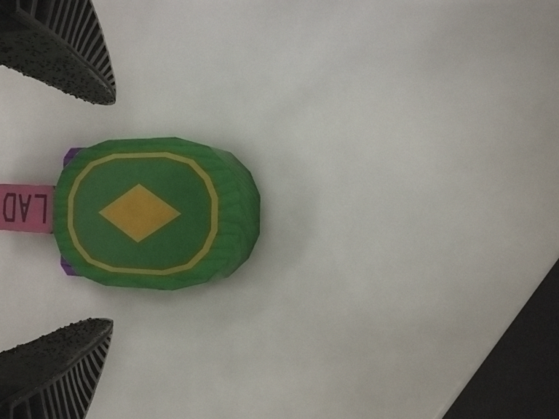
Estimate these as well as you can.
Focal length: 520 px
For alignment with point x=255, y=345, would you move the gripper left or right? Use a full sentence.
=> The lateral correction needed for point x=255, y=345 is to the right.
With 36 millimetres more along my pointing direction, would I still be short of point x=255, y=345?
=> No
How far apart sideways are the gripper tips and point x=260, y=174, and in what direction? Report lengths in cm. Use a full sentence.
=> The off-center distance of point x=260, y=174 from the gripper centerline is 5 centimetres to the right.
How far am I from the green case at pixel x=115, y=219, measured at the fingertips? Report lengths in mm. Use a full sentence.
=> The gap from the gripper tips to the green case at pixel x=115, y=219 is around 12 millimetres.
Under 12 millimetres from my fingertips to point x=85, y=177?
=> No
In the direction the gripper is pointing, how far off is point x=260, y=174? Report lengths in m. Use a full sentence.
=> The forward distance from the fingertips along the gripper's axis to point x=260, y=174 is 0.02 metres.
